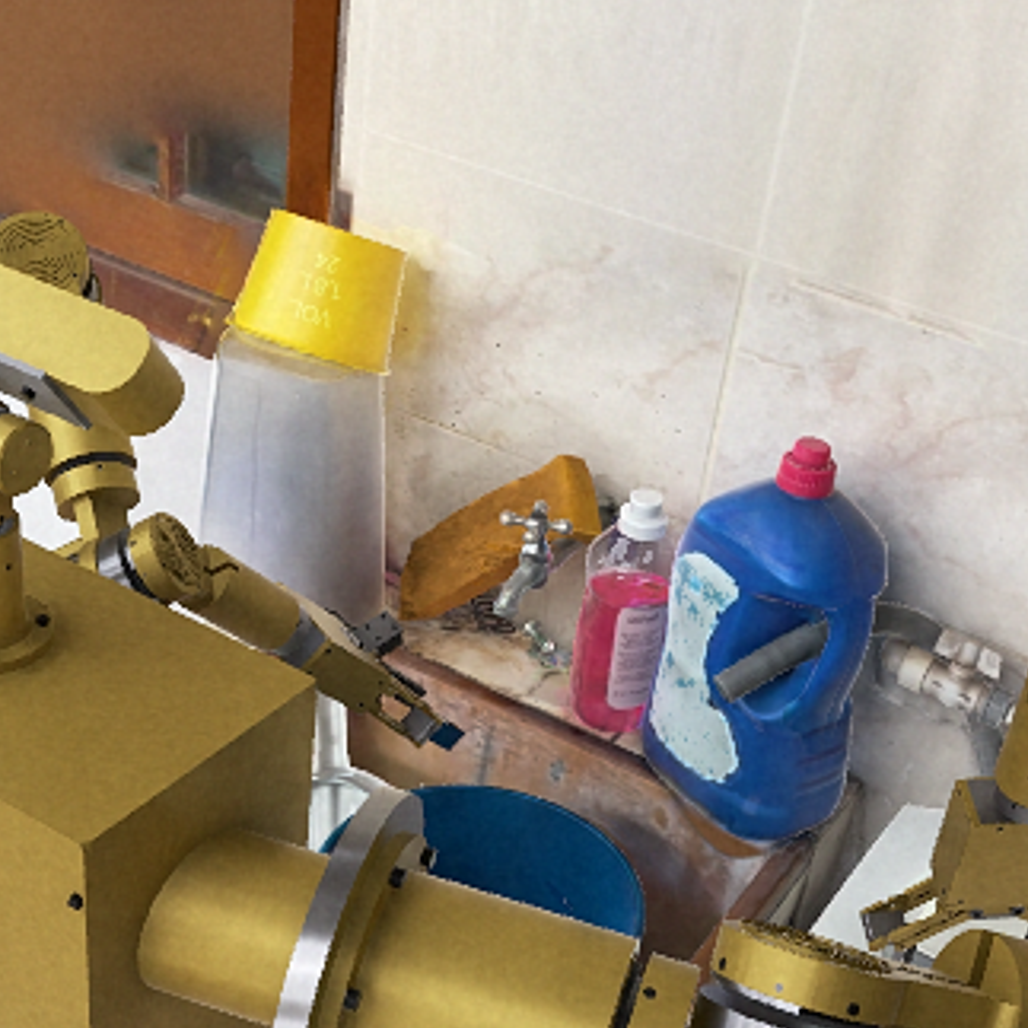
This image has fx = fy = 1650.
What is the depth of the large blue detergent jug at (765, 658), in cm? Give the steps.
Real span: about 17.4 cm
Edges: (665, 637), (855, 677)
Span in the image = sqrt((855 - 665)^2 + (677 - 637)^2) = 194 px
Depth = focal length * real span / span in the image = 1650 * 17.4 / 194 = 148.0 cm
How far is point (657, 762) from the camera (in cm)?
152.9
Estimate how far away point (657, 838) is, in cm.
156.8
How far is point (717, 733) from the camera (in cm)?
145.1
